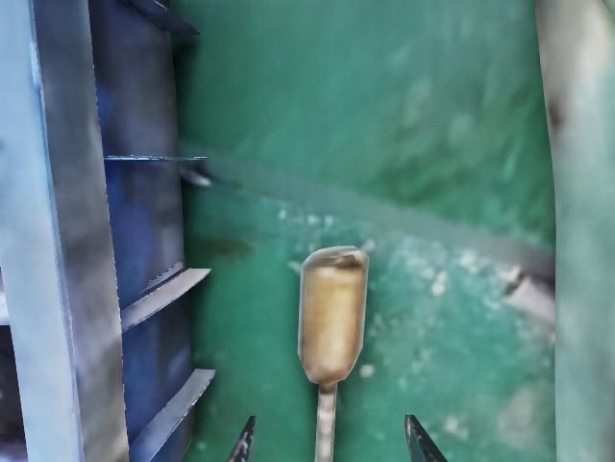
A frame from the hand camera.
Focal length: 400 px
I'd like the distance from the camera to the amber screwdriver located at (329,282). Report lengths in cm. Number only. 15.8
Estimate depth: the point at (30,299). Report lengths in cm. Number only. 9.5
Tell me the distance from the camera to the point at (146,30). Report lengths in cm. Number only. 15.7
